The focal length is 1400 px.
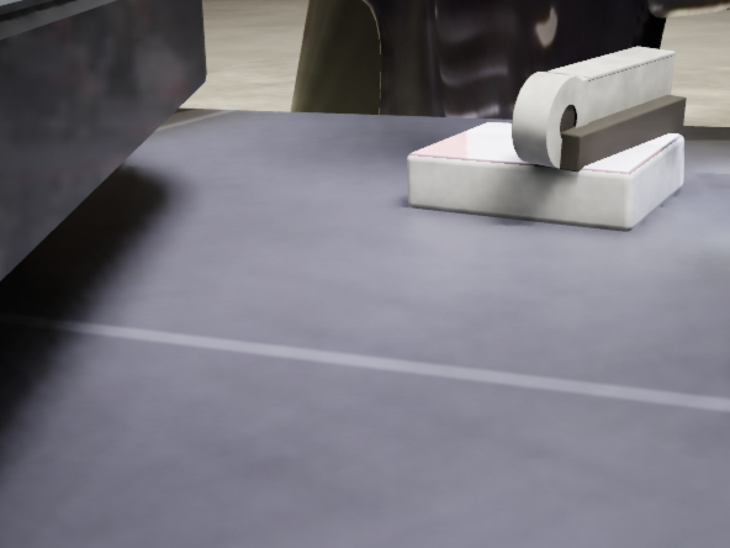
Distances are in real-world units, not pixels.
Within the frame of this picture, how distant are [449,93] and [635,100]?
566 millimetres

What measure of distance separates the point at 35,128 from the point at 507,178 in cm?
26.3

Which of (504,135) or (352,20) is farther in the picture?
(352,20)

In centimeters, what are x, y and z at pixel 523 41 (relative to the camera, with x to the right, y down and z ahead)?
(13.1, -19.2, 115.4)

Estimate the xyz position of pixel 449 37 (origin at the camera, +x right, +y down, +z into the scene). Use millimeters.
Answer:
(65, -181, 1068)

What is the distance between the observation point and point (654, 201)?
508mm

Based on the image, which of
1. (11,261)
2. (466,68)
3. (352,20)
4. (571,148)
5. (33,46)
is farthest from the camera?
(466,68)

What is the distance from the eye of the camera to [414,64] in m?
0.973

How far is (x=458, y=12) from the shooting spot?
106.2 centimetres

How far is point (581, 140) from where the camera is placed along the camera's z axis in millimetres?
484

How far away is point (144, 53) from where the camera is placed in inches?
15.51

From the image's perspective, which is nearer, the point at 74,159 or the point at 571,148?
the point at 74,159

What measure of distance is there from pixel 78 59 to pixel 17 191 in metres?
0.062

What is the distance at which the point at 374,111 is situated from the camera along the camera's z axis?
3.011ft

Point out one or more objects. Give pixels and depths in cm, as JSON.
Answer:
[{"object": "small white carton", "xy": [487, 186], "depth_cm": 51.2}]

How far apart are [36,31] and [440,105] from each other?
0.821 m

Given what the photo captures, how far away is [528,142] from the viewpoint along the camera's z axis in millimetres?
482

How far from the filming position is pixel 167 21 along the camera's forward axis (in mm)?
436
